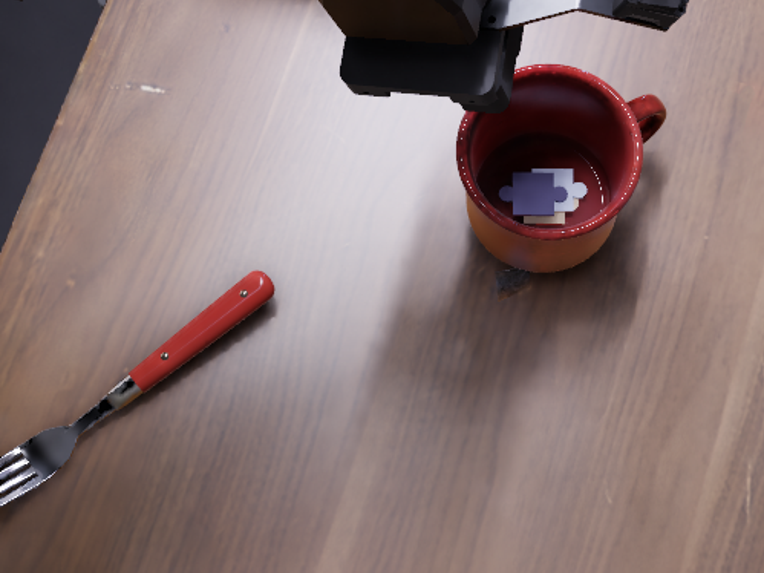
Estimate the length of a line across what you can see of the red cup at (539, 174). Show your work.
Real span ≈ 11.1 cm
Opposite edges: (502, 261), (584, 70)
Span in the image = √((584 − 502)² + (261 − 70)²) = 208 px
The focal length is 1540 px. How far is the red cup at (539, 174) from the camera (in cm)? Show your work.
Depth = focal length × real span ÷ span in the image = 1540 × 11.1 ÷ 208 = 82.2 cm
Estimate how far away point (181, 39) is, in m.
0.854
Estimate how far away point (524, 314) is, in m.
0.813
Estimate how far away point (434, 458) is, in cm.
79.1
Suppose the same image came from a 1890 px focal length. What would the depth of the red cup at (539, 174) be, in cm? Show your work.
Depth = focal length × real span ÷ span in the image = 1890 × 11.1 ÷ 208 = 100.9 cm
